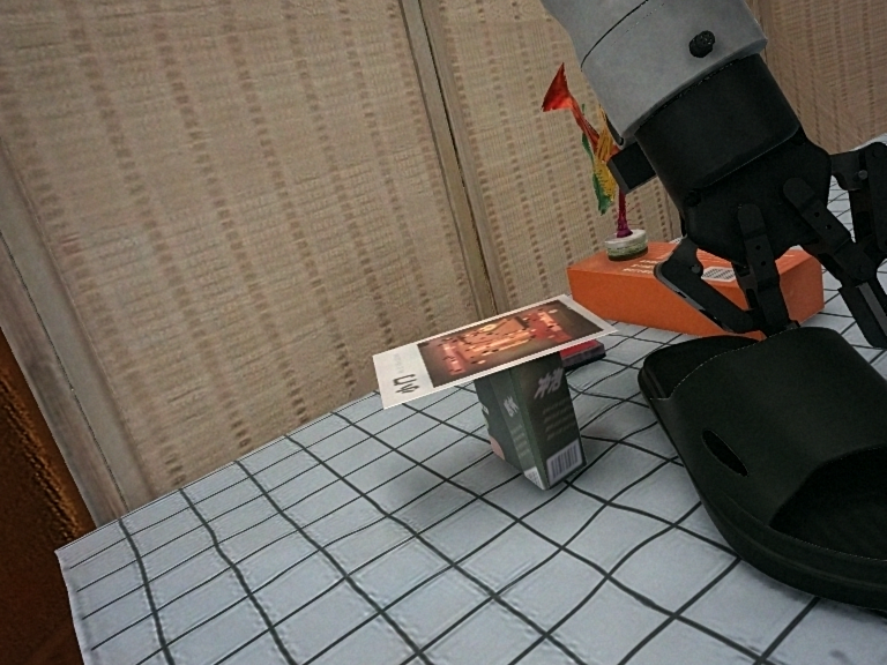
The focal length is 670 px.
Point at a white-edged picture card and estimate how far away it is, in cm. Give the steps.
Position in the image: (557, 322)
Edge pixels: (378, 382), (589, 311)
Span in pixels = sqrt((589 - 378)**2 + (382 - 311)**2) = 223 px
Real span ~ 13.8 cm
Depth = focal length * real span / span in pixels = 670 * 13.8 / 223 = 41.5 cm
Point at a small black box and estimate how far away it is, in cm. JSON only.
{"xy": [543, 450], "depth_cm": 39.5}
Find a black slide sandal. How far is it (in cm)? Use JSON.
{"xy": [738, 420], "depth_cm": 33.4}
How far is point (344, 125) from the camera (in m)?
0.688
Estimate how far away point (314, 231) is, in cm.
66.7
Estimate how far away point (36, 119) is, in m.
0.504
